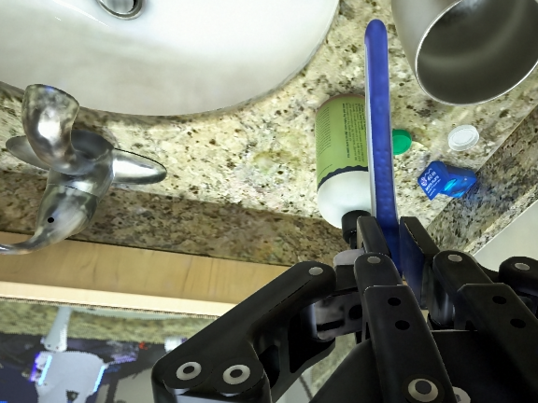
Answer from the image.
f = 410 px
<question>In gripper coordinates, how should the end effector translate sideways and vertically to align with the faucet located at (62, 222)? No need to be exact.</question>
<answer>left by 26cm / down by 7cm</answer>
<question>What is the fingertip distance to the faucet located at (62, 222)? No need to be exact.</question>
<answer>35cm</answer>
